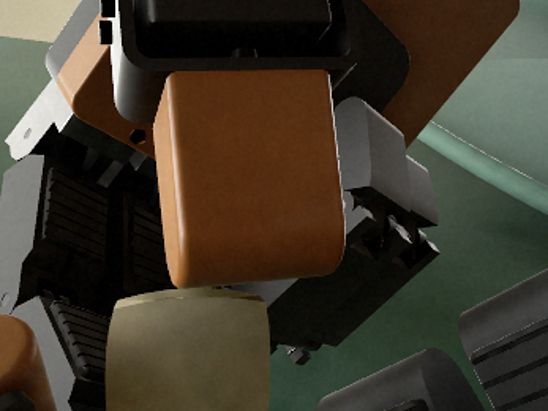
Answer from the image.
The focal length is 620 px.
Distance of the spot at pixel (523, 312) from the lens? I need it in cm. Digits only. 8.9
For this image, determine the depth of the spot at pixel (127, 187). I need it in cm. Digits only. 21.3
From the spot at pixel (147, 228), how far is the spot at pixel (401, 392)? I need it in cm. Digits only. 11.8
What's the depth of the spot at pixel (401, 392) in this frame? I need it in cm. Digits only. 9.7
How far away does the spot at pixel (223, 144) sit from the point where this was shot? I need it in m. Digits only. 0.086
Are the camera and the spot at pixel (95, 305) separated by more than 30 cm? nope
